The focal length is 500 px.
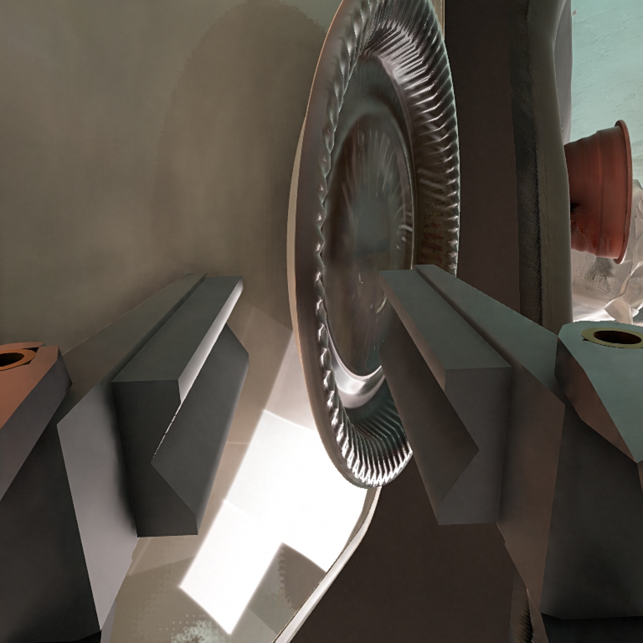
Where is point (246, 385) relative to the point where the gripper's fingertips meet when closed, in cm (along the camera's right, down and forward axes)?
(-1.9, 1.8, 2.6)

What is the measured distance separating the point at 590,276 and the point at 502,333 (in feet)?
2.006

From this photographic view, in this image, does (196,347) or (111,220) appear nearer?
(196,347)

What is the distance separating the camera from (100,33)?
87mm

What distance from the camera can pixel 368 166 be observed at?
186 mm

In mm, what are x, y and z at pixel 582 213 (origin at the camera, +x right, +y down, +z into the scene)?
(229, -95, 437)

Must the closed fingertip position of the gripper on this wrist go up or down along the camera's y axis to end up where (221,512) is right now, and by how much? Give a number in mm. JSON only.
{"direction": "down", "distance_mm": 52}

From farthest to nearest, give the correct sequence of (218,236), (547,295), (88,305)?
1. (547,295)
2. (218,236)
3. (88,305)

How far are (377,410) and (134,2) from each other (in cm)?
16.5

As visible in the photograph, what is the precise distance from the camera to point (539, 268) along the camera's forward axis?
367 mm

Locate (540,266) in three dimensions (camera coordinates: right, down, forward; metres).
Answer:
(0.162, -0.040, 0.367)

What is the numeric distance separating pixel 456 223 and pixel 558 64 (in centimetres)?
44.7

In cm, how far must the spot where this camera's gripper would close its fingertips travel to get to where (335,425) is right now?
3.6

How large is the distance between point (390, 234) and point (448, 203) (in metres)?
0.055

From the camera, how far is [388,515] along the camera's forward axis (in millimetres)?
369

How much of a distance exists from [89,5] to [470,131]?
37.1cm

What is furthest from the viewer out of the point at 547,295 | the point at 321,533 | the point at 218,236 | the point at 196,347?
the point at 547,295

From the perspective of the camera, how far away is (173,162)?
0.344 ft

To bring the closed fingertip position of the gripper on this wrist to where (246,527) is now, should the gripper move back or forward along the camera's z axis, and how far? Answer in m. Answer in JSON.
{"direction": "forward", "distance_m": 0.035}

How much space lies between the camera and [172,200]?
0.105 meters

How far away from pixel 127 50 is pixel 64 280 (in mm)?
45

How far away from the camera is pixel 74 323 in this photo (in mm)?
87

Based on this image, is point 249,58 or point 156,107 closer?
point 156,107

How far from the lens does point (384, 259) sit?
212 mm

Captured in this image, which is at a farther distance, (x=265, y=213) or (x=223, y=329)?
(x=265, y=213)

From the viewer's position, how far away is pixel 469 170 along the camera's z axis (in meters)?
0.398

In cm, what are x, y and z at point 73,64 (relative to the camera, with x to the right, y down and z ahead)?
(-4.1, -4.3, 8.3)
